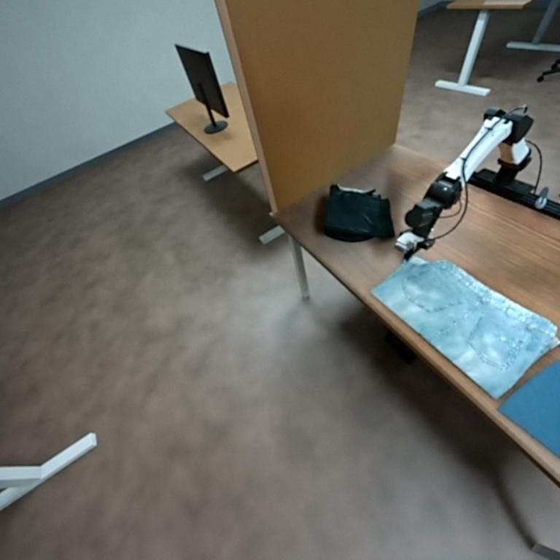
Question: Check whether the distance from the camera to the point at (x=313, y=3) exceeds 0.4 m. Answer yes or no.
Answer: yes

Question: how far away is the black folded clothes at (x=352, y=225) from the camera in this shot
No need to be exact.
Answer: ~1.0 m

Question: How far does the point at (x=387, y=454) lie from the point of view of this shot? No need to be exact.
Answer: ~1.2 m

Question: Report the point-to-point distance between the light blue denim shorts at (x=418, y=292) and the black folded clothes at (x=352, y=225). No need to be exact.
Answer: ~0.4 m

